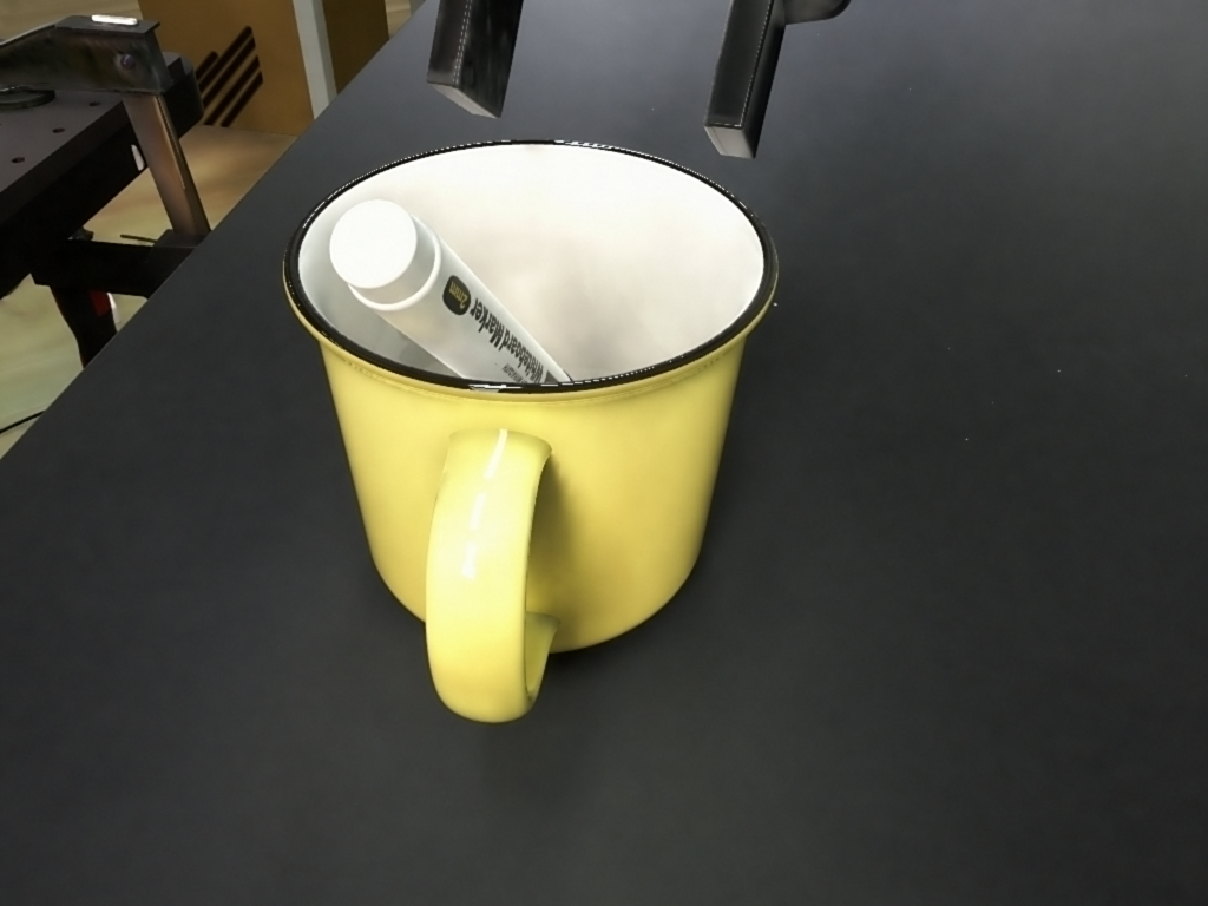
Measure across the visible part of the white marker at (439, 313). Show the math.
True size ≈ 1.4 cm
Endpoints: (411, 339), (478, 278)
Size in pixels = √((478 - 411)² + (339 - 278)²) = 91 px
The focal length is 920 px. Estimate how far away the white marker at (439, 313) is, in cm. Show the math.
Distance from the camera = focal length · true size / size in pixels = 920 · 1.4 / 91 = 14.2 cm
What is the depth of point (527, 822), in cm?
18.4
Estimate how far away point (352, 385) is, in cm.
16.8
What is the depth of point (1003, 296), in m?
0.335
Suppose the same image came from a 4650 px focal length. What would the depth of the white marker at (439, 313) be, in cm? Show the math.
Distance from the camera = focal length · true size / size in pixels = 4650 · 1.4 / 91 = 71.5 cm
